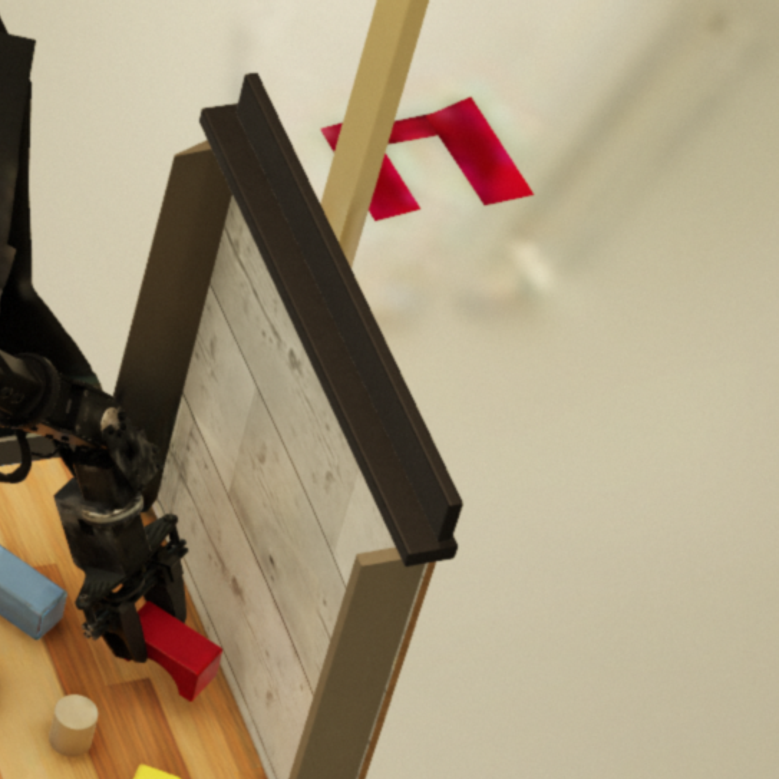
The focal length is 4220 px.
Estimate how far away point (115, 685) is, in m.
2.734
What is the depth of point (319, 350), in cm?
243.4
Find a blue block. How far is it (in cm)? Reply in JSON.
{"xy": [27, 590], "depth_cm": 273.4}
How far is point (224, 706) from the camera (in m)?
2.735
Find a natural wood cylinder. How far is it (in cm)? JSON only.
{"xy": [78, 728], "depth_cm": 267.1}
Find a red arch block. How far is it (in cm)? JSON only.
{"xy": [174, 639], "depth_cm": 269.7}
